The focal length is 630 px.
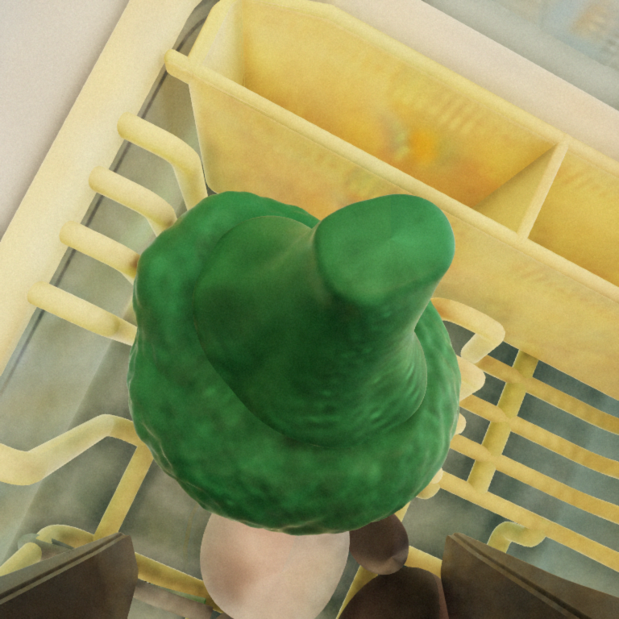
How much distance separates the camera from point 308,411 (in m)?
0.072

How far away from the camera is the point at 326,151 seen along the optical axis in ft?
0.293

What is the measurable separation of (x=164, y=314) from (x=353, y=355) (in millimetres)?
26

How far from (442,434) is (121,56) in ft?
0.216

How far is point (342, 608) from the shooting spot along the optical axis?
13.8 centimetres

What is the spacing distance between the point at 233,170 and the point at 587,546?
0.331 ft

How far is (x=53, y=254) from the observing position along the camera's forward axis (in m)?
0.083

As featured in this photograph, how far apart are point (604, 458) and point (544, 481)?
0.045 feet

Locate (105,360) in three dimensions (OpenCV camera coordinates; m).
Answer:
(-0.045, 0.011, 0.138)

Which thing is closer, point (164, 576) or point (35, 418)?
point (35, 418)

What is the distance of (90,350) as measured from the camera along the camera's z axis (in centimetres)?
12.5

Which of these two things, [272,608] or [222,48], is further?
[272,608]

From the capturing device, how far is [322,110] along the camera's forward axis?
0.360 ft

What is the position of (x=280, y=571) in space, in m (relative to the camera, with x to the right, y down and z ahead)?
(-0.005, 0.046, 0.111)

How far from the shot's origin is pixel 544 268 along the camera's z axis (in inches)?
3.68

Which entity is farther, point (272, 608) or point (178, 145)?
point (272, 608)

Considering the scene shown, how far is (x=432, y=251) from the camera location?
2.42 inches
